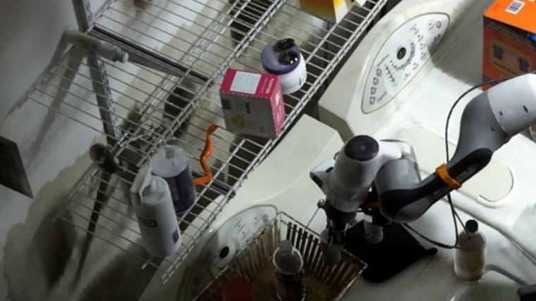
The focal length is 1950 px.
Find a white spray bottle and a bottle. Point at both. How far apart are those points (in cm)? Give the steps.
White spray bottle: at (159, 230), depth ≈ 407.7 cm
Bottle: at (470, 264), depth ≈ 436.1 cm
Gap in the image plane ≈ 68.6 cm
Depth gap = 436.1 - 407.7 = 28.4 cm
Distance = √(gap in the image plane² + depth gap²) = √(68.6² + 28.4²) = 74.2 cm
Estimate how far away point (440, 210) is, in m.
4.54
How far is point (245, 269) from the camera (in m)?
4.47
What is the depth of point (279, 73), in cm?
433.6
